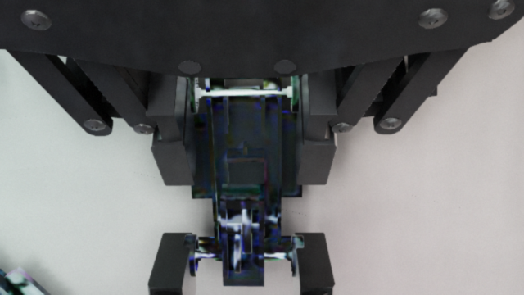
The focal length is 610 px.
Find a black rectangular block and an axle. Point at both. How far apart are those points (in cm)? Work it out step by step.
Black rectangular block: at (250, 247), depth ≈ 13.6 cm
Axle: at (294, 100), depth ≈ 14.5 cm
Difference across the image ≈ 3.5 cm
Depth difference = 14.5 - 13.6 = 0.9 cm
Distance = √(difference across the image² + depth difference²) = √(3.5² + 0.9²) = 3.6 cm
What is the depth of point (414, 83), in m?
0.116
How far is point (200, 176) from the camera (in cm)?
16.1
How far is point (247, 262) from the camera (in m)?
0.147
